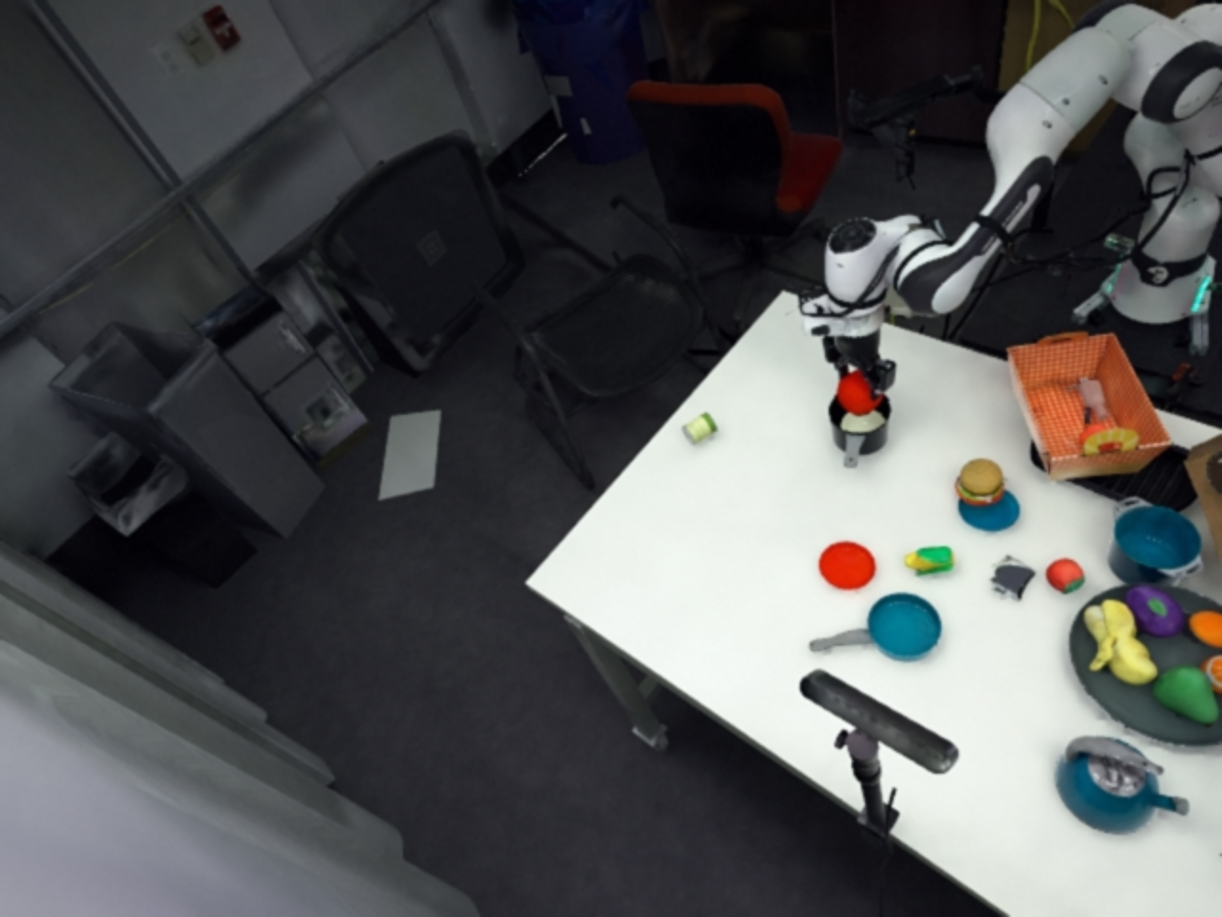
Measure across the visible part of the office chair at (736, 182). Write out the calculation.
Physical size ≈ 62.6 cm
Edge pixels: (667, 221), (823, 135)
Size in the image = √((823 − 667)² + (221 − 135)²) = 178 px
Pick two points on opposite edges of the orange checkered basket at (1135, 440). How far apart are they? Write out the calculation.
Physical size ≈ 19.6 cm
Edge pixels: (1029, 427), (1139, 382)
Size in the image = √((1139 − 1029)² + (427 − 382)²) = 119 px
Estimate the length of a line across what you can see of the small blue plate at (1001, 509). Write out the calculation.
Physical size ≈ 9.9 cm
Edge pixels: (960, 517), (1019, 507)
Size in the image = √((1019 − 960)² + (517 − 507)²) = 60 px
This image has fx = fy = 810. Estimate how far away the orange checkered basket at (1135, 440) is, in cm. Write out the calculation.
Distance from the camera = focal length × physical size / size in the image = 810 × 19.6 / 119 = 133.4 cm
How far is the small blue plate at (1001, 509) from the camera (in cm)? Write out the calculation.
Distance from the camera = focal length × physical size / size in the image = 810 × 9.9 / 60 = 133.7 cm
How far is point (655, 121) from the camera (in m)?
2.401
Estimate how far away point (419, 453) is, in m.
2.965
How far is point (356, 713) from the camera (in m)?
2.371
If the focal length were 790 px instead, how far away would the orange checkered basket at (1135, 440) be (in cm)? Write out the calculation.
Distance from the camera = focal length × physical size / size in the image = 790 × 19.6 / 119 = 130.1 cm
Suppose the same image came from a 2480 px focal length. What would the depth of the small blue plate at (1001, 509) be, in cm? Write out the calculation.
Distance from the camera = focal length × physical size / size in the image = 2480 × 9.9 / 60 = 409.2 cm
